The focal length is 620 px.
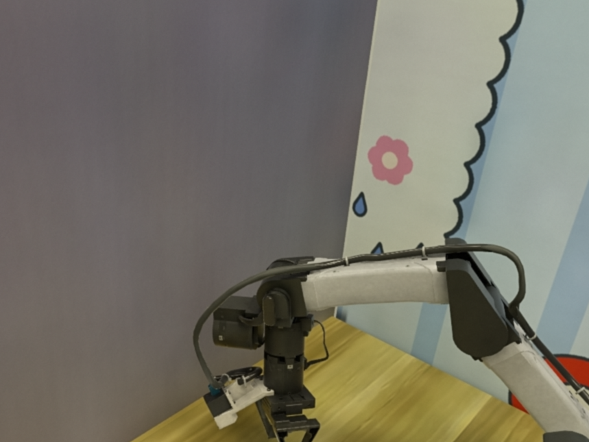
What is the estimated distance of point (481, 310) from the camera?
75.7cm

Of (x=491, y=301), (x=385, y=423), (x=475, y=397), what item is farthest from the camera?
(x=475, y=397)

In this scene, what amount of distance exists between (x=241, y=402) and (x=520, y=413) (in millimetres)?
532

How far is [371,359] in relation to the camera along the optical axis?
119.6 centimetres

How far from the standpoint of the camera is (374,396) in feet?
3.608

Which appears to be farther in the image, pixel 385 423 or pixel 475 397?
pixel 475 397

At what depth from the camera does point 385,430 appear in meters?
1.027

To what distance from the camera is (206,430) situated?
3.203ft

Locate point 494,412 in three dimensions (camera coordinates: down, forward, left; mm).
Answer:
(333, 1099, -342)

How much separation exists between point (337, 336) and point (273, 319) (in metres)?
0.467

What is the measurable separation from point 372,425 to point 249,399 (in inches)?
10.95

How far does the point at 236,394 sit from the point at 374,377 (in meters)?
0.363

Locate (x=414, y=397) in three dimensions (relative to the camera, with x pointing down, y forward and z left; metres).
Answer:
(0.313, 1.110, -0.210)

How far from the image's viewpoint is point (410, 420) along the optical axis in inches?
41.55

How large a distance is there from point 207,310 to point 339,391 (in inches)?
16.06

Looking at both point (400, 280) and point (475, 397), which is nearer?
point (400, 280)

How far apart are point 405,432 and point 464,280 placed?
395mm

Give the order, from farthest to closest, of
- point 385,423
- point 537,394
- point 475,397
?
point 475,397 > point 385,423 > point 537,394

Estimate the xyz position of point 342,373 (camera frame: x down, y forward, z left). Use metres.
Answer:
(0.282, 1.148, -0.087)

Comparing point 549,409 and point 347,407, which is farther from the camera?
point 347,407

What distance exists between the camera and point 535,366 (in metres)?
0.798

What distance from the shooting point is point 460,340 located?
30.63 inches

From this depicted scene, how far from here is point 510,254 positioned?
757mm
